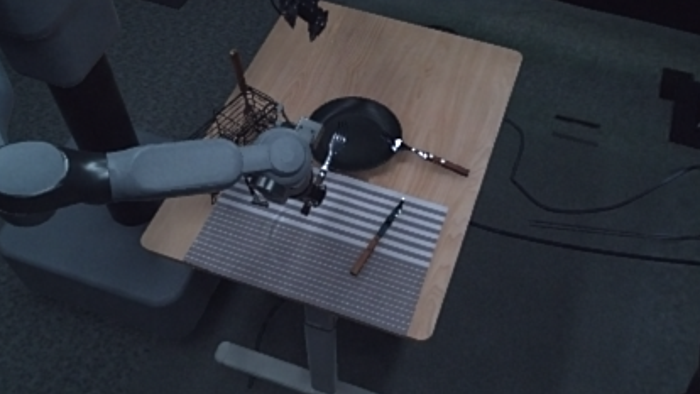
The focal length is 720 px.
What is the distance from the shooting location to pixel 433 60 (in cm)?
172.0

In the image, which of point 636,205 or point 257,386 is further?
point 636,205

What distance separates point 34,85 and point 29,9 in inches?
56.09

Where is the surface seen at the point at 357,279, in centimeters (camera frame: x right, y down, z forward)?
(1.5, 15.9, 137.8)

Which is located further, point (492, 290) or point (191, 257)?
point (492, 290)

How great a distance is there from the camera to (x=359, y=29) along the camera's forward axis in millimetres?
1779

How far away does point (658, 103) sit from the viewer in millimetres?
2447

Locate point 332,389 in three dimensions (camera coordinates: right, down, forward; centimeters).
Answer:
(-4.4, 47.6, 177.8)

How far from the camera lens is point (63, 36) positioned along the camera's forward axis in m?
1.29

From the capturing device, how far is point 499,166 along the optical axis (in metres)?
2.29

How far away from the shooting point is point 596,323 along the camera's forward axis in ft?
6.48

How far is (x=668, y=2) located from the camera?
234.3 centimetres

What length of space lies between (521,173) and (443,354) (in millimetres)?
674

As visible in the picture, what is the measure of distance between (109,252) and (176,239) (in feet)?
1.52

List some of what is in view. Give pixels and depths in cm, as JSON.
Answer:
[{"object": "knife", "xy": [366, 256], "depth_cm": 139.6}, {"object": "fork", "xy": [455, 166], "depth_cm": 151.6}]

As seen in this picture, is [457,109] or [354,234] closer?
[354,234]

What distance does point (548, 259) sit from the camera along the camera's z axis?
82.42 inches

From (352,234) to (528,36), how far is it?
4.973 ft
